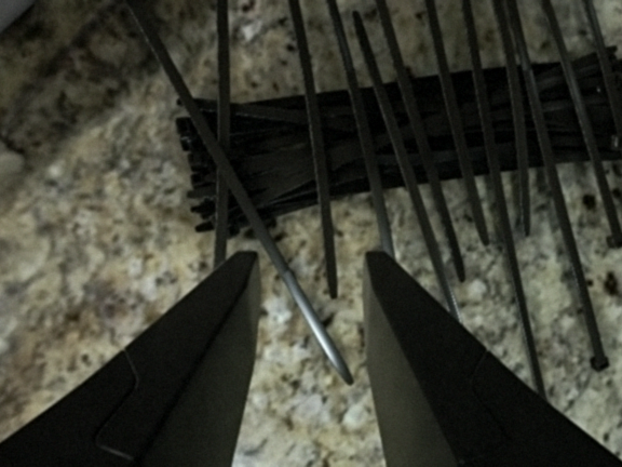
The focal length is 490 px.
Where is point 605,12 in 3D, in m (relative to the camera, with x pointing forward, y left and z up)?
(0.233, -0.144, 0.108)

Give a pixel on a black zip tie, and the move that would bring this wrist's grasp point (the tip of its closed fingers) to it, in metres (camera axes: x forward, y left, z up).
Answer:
[305, 63], offset (0.105, 0.003, 0.078)

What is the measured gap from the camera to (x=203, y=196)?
194 mm

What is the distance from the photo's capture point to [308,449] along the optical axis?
21.1 centimetres

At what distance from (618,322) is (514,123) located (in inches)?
4.38

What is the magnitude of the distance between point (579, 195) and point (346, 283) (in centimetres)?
12.1

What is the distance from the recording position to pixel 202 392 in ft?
0.201

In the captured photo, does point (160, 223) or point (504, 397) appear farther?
point (160, 223)

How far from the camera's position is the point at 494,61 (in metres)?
0.225

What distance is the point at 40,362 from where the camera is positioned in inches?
7.78

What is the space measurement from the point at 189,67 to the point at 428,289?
0.466 ft

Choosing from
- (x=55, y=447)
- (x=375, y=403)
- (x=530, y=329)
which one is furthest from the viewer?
(x=530, y=329)

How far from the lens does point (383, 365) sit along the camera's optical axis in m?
0.073

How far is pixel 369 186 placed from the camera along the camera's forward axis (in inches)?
8.36

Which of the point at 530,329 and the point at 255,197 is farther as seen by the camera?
the point at 530,329

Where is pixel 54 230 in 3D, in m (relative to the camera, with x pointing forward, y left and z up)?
(0.199, 0.103, 0.001)

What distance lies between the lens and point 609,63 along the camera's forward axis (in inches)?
8.60

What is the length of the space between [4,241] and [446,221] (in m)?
0.181
